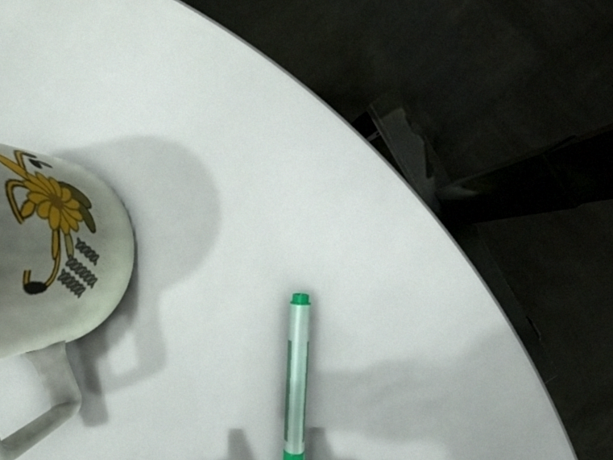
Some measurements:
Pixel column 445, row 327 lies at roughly 18.3 centimeters from the camera.
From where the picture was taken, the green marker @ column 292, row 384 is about 16.0 centimeters away.
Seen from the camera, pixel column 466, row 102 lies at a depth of 101.0 centimeters.
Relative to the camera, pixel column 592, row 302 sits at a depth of 102.9 centimeters.
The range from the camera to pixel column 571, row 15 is 106.2 centimeters.
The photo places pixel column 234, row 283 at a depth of 16.8 centimeters.
